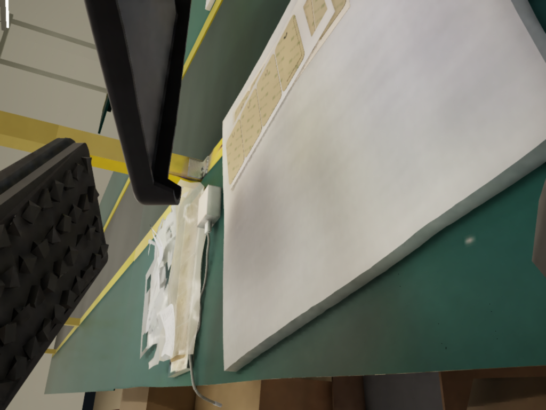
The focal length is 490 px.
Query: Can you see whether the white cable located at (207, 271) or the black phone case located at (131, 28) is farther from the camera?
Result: the white cable
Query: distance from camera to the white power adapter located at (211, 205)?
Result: 29.3 inches
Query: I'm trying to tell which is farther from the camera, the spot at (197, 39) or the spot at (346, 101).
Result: the spot at (197, 39)
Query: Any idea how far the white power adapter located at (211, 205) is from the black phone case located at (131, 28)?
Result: 24.0 inches
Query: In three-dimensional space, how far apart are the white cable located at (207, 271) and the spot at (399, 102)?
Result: 18.4 inches
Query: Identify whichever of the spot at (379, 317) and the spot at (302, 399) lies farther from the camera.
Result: the spot at (302, 399)
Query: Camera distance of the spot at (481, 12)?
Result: 11.5 inches
